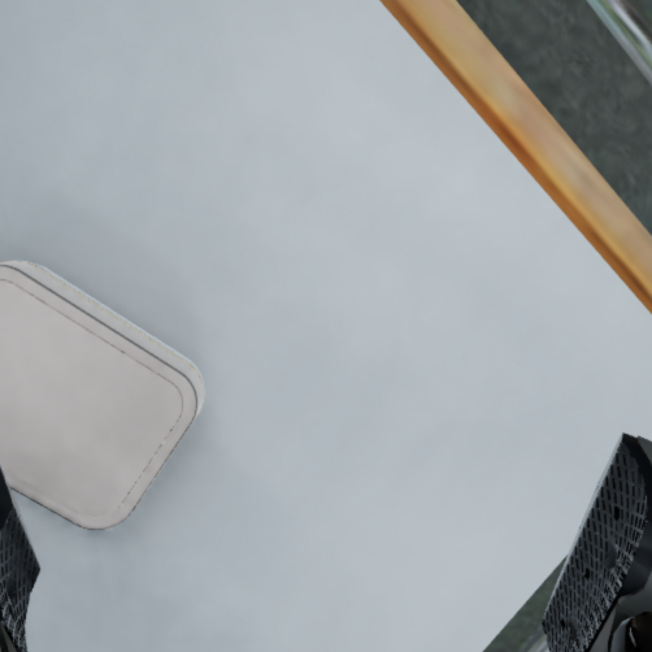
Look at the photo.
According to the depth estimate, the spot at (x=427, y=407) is 36.6 cm from the camera.
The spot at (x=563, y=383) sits 38.6 cm from the camera.
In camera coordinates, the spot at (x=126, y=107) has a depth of 31.7 cm.
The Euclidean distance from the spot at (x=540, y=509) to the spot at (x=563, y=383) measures 8.6 cm.
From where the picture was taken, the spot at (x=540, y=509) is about 38.8 cm away.
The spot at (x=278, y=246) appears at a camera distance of 34.0 cm.
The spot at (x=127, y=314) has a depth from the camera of 32.4 cm.
